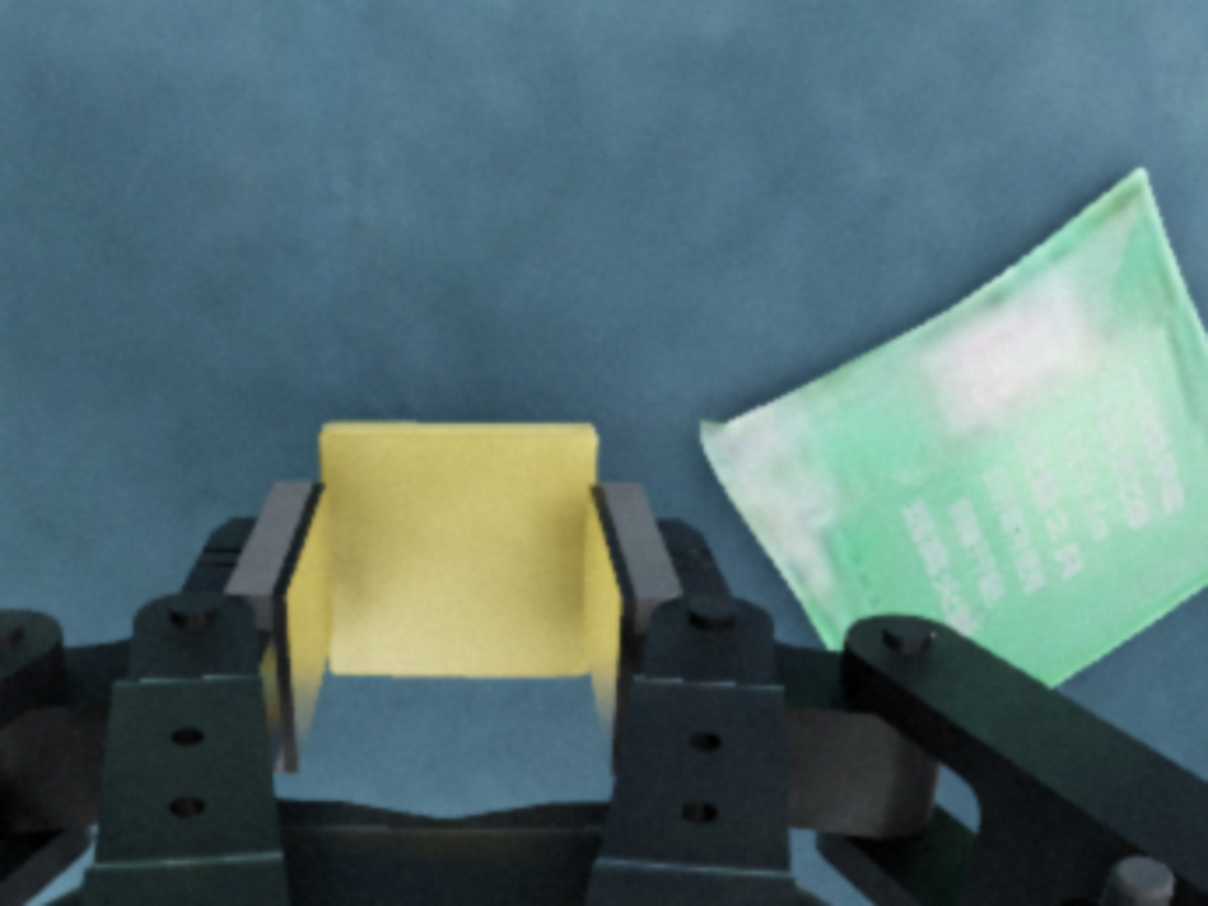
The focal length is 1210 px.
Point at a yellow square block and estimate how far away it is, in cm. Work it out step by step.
Location: (449, 512)
Opposite edges: (330, 549), (583, 549)
Span in pixels = 583 - 330 = 253 px
Physical span ≈ 3.3 cm
Distance from the camera = focal length × physical span / span in pixels = 1210 × 3.3 / 253 = 15.8 cm
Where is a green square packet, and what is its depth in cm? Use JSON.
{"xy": [1059, 376], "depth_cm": 19.7}
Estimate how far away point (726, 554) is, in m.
0.210
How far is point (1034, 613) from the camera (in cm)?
20.8
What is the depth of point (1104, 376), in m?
0.197
